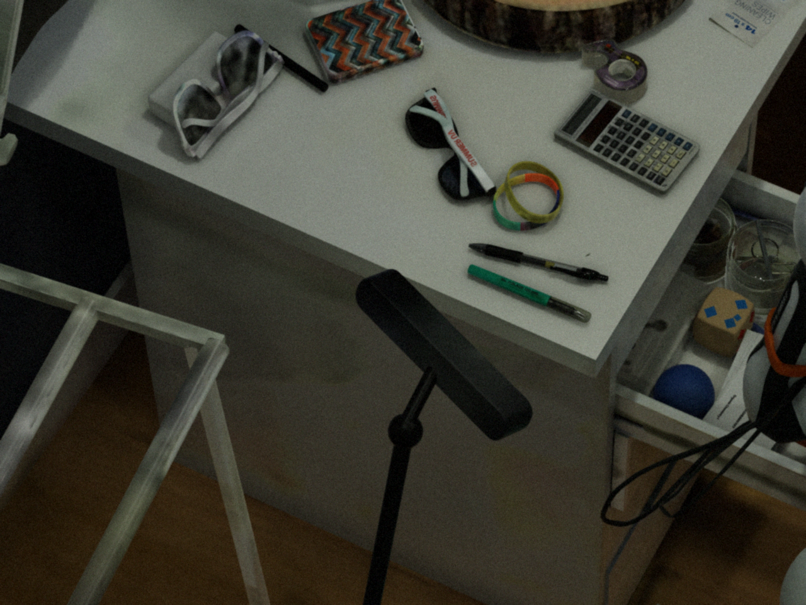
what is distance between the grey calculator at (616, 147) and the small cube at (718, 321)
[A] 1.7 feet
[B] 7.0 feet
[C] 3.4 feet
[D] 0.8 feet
D

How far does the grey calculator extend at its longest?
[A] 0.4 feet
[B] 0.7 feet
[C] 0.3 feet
A

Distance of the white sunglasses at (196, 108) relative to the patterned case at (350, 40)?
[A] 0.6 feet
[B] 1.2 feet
A

